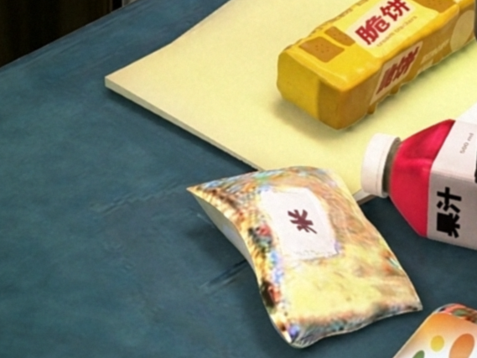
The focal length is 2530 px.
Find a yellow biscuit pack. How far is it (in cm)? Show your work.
Location: (339, 75)
Edge pixels: (355, 3), (407, 82)
Size in pixels = sqrt((407 - 355)^2 + (82 - 3)^2) = 95 px
True size ≈ 6.6 cm
Depth = focal length * true size / size in pixels = 2530 * 6.6 / 95 = 175.8 cm
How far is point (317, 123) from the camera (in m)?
1.76
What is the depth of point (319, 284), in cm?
159.8
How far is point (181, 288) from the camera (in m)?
1.64
